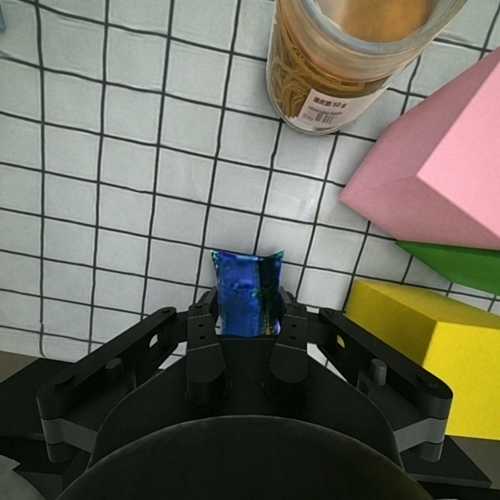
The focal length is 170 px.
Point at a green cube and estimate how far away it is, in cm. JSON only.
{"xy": [475, 269], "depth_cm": 11.3}
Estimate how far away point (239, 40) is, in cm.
12.7
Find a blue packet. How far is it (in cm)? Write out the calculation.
Position in the image: (248, 300)
Edge pixels: (217, 293), (278, 293)
Size in pixels = 278 - 217 = 61 px
Actual size ≈ 4.7 cm
Depth = focal length · actual size / size in pixels = 170 · 4.7 / 61 = 13.1 cm
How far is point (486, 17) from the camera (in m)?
0.13
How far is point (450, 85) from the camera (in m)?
0.09
